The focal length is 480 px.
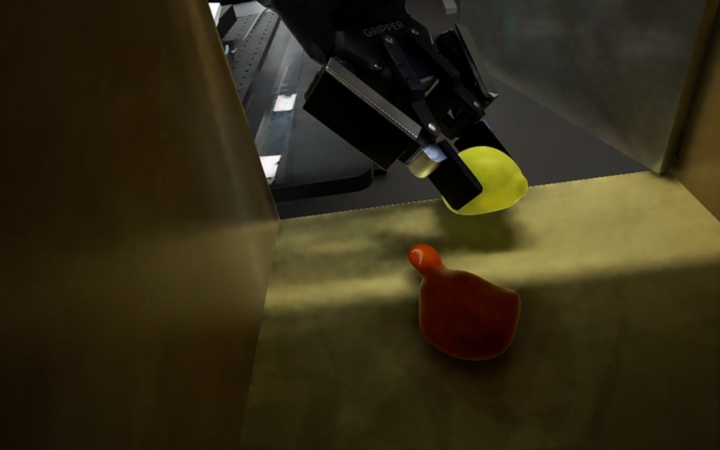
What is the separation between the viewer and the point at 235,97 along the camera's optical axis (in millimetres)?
267

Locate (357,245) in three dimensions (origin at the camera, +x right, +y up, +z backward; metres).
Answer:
(-0.002, -0.012, -0.296)

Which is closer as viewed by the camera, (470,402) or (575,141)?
(470,402)

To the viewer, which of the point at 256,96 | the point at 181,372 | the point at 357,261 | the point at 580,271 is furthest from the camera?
the point at 256,96

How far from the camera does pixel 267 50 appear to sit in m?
0.771

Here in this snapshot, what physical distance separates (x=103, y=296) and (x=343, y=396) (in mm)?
122

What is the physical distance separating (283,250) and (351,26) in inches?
5.49

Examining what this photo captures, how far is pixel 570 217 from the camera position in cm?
28.6

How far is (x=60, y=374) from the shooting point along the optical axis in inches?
4.27

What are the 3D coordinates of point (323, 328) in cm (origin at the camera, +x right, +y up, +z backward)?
(-1.9, -5.4, -24.9)

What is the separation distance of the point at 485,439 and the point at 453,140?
172.0 cm

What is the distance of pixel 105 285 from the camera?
0.129m

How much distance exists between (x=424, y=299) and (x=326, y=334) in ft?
0.179

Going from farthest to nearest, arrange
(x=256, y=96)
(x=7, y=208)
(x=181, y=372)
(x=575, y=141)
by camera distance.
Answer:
(x=575, y=141) → (x=256, y=96) → (x=181, y=372) → (x=7, y=208)

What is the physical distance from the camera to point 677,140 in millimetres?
289

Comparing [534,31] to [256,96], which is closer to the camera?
[534,31]

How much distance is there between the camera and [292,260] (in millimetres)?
294

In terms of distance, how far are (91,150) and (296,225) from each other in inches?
7.65

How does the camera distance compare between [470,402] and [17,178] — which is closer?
[17,178]

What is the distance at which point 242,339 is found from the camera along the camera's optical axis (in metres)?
0.227

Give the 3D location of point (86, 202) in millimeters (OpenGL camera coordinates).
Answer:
(-72, 6, -125)

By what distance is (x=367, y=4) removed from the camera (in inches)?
10.57

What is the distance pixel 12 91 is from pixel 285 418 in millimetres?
163
